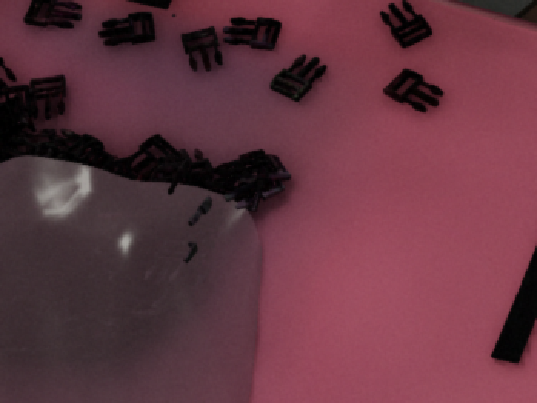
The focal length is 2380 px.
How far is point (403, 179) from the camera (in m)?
1.45
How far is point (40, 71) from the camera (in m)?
1.52
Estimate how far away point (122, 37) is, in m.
1.53
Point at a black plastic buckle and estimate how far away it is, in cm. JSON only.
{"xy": [76, 16], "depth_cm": 153.7}
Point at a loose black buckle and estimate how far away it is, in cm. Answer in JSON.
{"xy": [130, 29], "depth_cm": 152.5}
